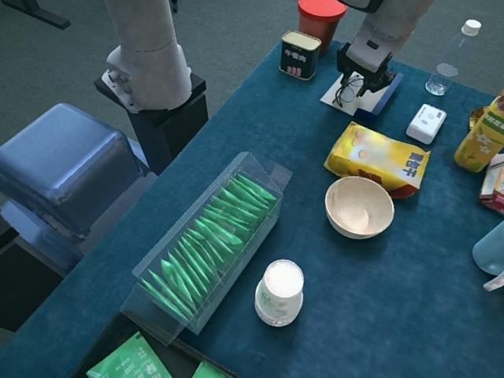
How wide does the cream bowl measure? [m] Best guess: 0.12 metres.
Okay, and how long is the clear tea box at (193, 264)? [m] About 0.32 metres.
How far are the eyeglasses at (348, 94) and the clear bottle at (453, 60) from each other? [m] The distance is about 0.23 metres.
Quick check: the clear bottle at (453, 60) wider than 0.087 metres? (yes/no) No.
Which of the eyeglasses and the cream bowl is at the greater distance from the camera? Looks like the eyeglasses.
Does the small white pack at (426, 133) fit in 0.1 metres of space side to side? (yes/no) Yes.
